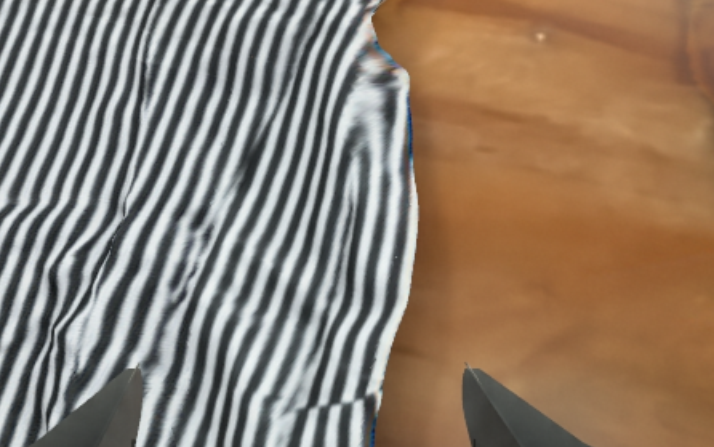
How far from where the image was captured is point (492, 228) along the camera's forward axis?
27.8cm

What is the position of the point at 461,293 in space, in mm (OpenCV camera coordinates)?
(32, 22, 266)

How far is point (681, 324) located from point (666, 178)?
0.053 metres

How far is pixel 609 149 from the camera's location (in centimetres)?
29.7

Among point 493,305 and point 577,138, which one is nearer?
point 493,305

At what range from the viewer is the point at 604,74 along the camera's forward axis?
31.4cm

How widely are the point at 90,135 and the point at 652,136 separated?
0.198m

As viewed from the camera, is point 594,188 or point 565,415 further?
point 594,188

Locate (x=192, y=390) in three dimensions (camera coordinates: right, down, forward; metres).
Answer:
(-0.048, 0.049, 0.241)

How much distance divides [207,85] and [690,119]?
0.173 meters

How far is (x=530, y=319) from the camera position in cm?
26.4

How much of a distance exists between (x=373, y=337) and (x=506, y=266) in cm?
5.9

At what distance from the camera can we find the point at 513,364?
256 mm

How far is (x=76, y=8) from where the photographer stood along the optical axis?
0.301m

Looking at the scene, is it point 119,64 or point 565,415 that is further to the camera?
point 119,64

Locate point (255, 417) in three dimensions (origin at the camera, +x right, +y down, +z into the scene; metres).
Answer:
(-0.028, 0.053, 0.228)

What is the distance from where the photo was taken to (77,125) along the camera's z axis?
28.2cm

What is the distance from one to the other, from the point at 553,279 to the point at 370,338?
70mm

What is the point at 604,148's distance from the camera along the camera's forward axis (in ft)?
0.976

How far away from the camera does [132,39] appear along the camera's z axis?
29.3cm

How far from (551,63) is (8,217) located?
20.3 centimetres
